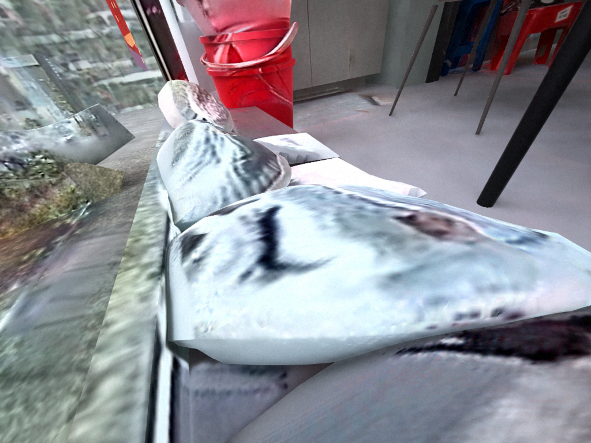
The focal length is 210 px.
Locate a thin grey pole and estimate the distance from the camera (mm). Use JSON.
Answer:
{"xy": [513, 38], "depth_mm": 628}

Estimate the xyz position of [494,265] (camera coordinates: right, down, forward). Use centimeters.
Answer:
(7.9, 1.7, 8.2)

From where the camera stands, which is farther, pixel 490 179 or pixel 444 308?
pixel 490 179

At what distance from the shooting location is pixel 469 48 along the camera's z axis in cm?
154.3

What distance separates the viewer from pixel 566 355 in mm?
61

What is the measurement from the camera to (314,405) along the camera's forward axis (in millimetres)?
84

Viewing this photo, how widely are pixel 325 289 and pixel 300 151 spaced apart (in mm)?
277

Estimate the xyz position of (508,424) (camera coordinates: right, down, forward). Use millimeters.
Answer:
(52, 50, 51)

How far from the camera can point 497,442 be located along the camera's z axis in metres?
0.049

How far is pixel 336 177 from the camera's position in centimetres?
24.4

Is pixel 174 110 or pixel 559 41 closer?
pixel 174 110

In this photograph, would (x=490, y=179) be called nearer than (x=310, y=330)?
No

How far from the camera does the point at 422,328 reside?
0.269ft

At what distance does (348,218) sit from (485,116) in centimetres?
96.0

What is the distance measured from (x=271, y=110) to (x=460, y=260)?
2.509ft

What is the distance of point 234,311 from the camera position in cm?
9.2

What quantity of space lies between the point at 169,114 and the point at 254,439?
0.492 meters

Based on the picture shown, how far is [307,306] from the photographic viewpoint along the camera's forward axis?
8.5cm

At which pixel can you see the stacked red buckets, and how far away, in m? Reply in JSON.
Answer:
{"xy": [261, 70], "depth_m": 0.628}
